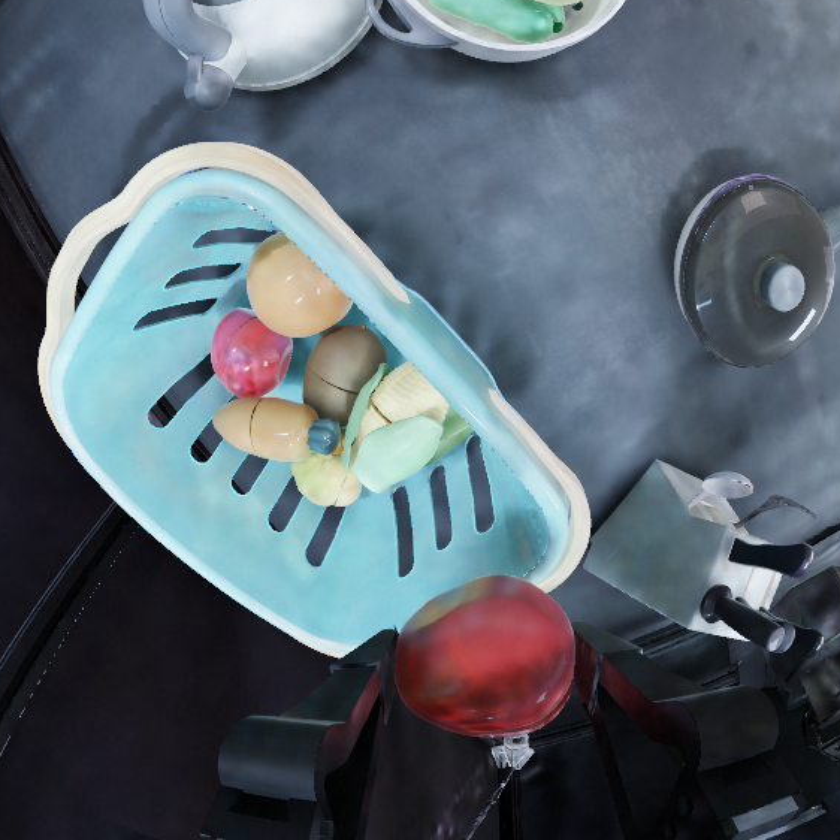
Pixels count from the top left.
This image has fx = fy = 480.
Estimate how far from the lens the pan lid at pixel (785, 245) is. (Unit: centimeters) Answer in a sentence. The camera is separated from the pan lid at pixel (785, 245) by 21.4 cm.
Estimate how far from the lens the orange carrot at pixel (284, 417) is. (Unit: centimeters) Answer in a sentence. The camera is separated from the orange carrot at pixel (284, 417) by 25.2 cm.
hmm, the orange carrot at pixel (284, 417)... left of my hand or right? Answer in a sentence. The orange carrot at pixel (284, 417) is positioned to the gripper's left.
In the photo, does the pan lid at pixel (785, 245) appear to the left of the hand? Return a boolean. false
